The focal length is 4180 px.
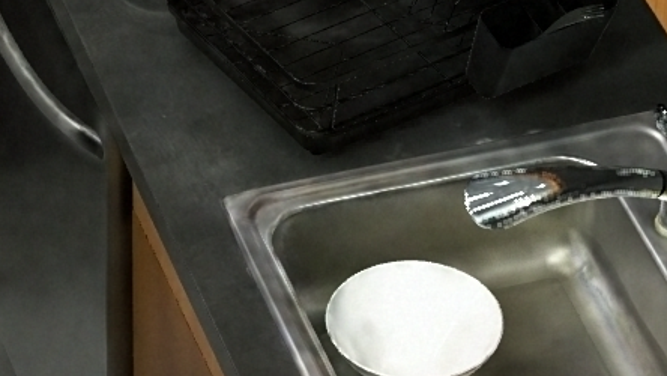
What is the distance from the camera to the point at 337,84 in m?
4.216

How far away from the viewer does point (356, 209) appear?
14.007 feet

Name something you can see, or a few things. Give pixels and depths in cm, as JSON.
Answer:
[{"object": "white bowl", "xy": [416, 312], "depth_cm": 426.8}, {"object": "black dish rack", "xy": [374, 23], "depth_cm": 445.7}]

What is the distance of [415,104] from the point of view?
4.311 m

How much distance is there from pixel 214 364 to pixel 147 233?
0.227 meters

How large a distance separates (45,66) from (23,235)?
35.3 centimetres

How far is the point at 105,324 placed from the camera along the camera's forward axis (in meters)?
4.587

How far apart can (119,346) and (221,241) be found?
44.4 centimetres

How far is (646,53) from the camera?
445.3cm

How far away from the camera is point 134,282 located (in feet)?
14.861

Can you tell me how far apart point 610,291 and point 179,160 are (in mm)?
466

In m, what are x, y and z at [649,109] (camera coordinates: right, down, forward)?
(0.332, -0.083, 4.381)

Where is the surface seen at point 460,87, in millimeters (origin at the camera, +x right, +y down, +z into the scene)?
(132, -104, 4349)

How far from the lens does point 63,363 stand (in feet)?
15.867

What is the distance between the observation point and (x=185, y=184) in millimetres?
4269
